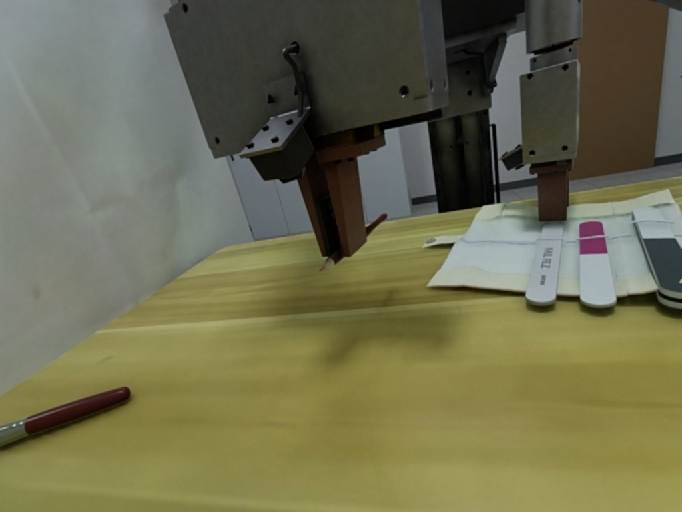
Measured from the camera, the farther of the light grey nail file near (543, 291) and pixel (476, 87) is pixel (476, 87).
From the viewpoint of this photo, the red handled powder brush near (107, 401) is 241 millimeters away.
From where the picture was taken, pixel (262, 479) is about 166 millimeters away.
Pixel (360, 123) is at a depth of 162 millimeters.
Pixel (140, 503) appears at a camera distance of 168 millimeters.
